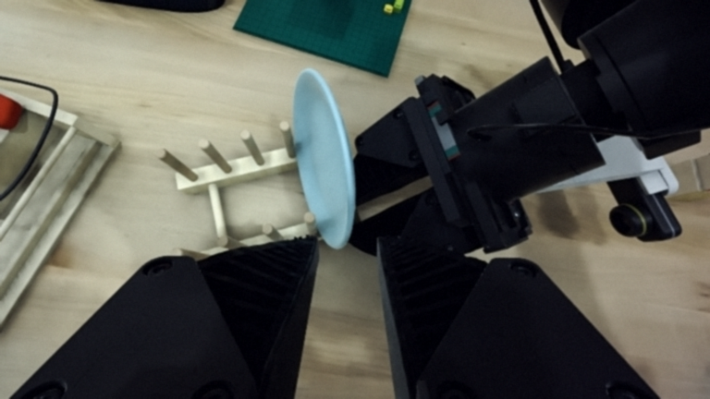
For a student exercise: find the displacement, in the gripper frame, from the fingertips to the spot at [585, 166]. Right 0.105m, up 0.028m, forward 0.011m.
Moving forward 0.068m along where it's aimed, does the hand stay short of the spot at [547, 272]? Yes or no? Yes.
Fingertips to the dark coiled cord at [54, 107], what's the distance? 0.226m.
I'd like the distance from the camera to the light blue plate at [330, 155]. 0.186m.
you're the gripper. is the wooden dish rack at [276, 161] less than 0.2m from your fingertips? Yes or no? Yes.
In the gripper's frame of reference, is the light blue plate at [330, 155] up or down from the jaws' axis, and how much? Up 0.016m.
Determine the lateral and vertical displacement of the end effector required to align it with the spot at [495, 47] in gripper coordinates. Right 0.155m, up 0.082m.
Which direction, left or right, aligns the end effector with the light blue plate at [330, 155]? Left.
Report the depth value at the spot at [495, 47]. 0.317m.
